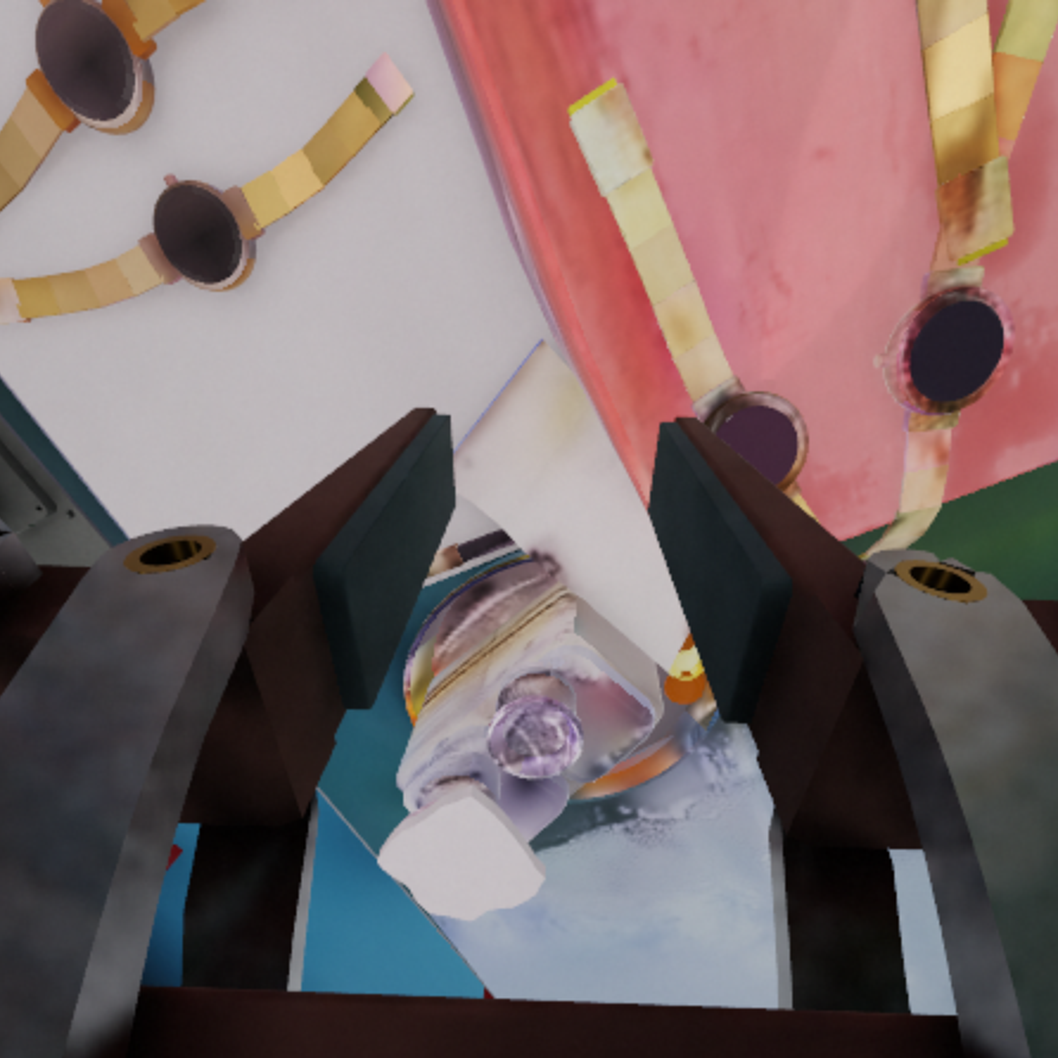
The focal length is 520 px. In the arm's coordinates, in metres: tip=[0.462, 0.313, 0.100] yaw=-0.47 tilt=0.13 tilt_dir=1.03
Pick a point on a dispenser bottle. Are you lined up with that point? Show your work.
Dispenser bottle: at (504, 710)
Spot straight below the gripper: (551, 398)
Error right in the image ≈ -0.014 m
Error up in the image ≈ -0.105 m
Image right, in the arm's axes = (cos(yaw), sin(yaw)) = (cos(-0.47), sin(-0.47)) = (0.892, -0.453)
Image up, in the arm's axes = (-sin(yaw), cos(yaw)) = (0.453, 0.892)
Move = error right × image right + error up × image up = -0.014 × (0.892, -0.453) + (-0.105) × (0.453, 0.892) = (-0.060, -0.087) m
Target = tip + move = (0.462, 0.313) + (-0.060, -0.087) = (0.402, 0.226) m
Distance to move = √((-0.060)² + (-0.087)²) = 0.106 m
Lined up (within 0.02 m)? 0.106 ≥ 0.02, so no
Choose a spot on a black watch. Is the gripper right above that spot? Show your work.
Black watch: at (72, 34)
Spot straight below the gripper: (551, 398)
Error right in the image ≈ -0.177 m
Error up in the image ≈ 0.121 m
Image right, in the arm's axes = (cos(yaw), sin(yaw)) = (cos(-0.47), sin(-0.47)) = (0.892, -0.453)
Image up, in the arm's axes = (-sin(yaw), cos(yaw)) = (0.453, 0.892)
Move = error right × image right + error up × image up = -0.177 × (0.892, -0.453) + 0.121 × (0.453, 0.892) = (-0.103, 0.188) m
Target = tip + move = (0.462, 0.313) + (-0.103, 0.188) = (0.359, 0.501) m
Distance to move = √((-0.103)² + 0.188²) = 0.214 m
Lined up (within 0.02 m)? 0.214 ≥ 0.02, so no
